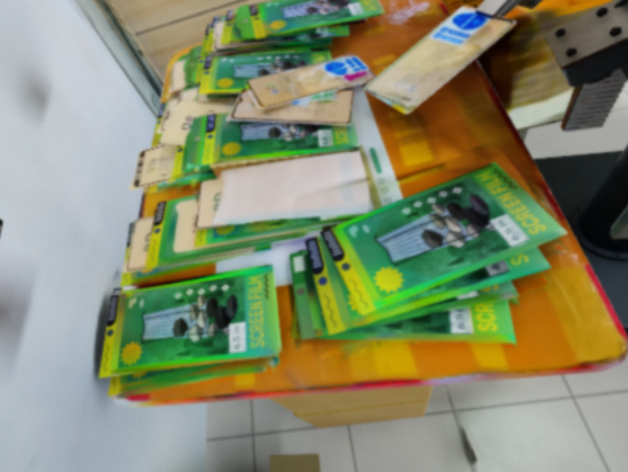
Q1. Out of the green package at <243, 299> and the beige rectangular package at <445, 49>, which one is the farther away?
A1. beige rectangular package

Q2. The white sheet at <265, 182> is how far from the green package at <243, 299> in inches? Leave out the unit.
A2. 5.6

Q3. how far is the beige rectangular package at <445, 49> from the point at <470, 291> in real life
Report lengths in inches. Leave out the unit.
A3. 11.7

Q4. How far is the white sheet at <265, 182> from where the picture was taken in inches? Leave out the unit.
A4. 17.6

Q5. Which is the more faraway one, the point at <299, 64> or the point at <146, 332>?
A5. point at <299, 64>

